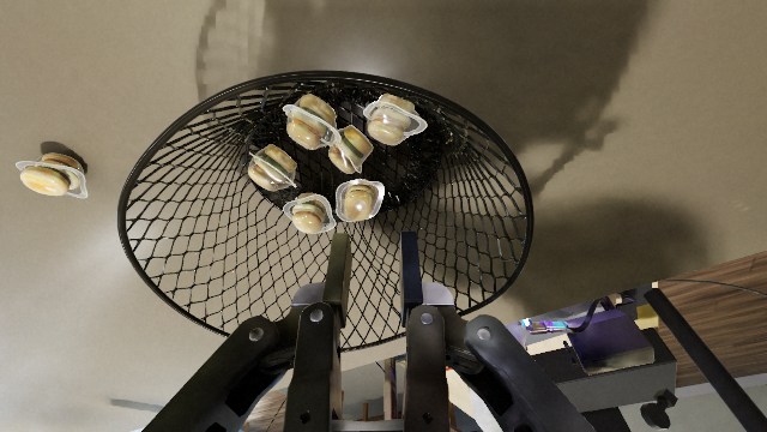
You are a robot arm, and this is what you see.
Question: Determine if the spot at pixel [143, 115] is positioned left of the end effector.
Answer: yep

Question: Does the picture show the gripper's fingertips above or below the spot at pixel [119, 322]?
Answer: above

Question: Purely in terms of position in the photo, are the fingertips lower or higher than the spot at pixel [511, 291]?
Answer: higher

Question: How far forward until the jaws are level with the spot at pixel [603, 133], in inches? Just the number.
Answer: 4.2

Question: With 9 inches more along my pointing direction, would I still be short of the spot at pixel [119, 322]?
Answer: nope

